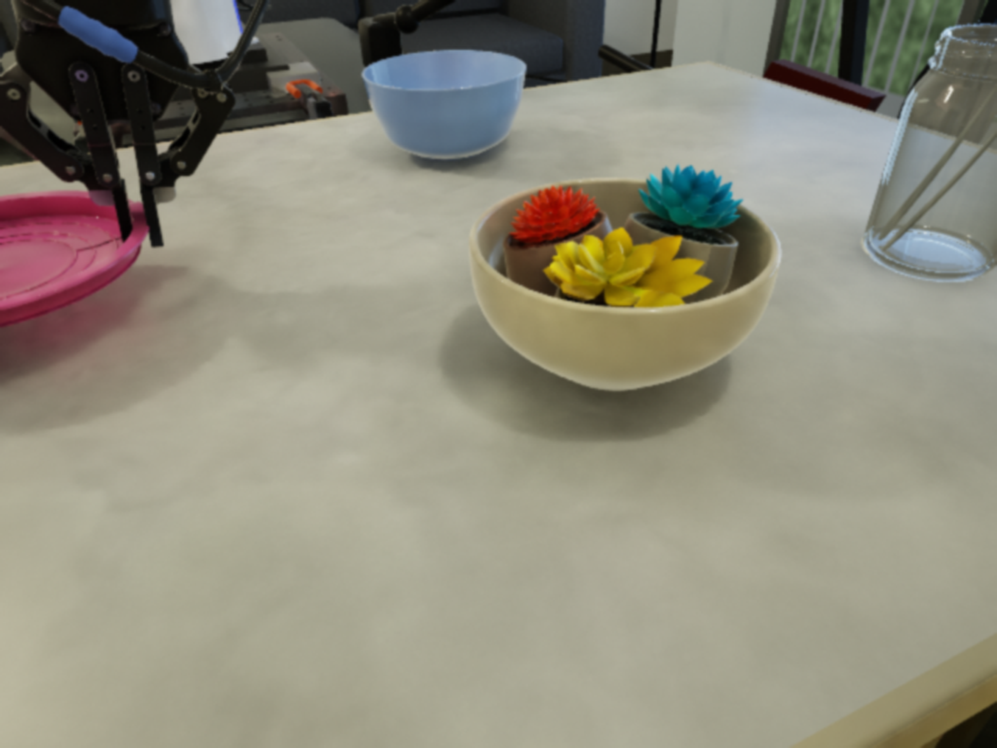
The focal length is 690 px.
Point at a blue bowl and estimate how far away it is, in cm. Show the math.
Position in the image: (432, 120)
Edge pixels: (370, 105), (519, 105)
Size in the image = 519 - 370 = 149 px
Real size ≈ 13.3 cm
Depth = focal length · real size / size in the image = 690 · 13.3 / 149 = 61.6 cm
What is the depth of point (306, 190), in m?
0.600
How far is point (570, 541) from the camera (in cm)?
28.3
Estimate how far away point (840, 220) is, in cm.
52.2
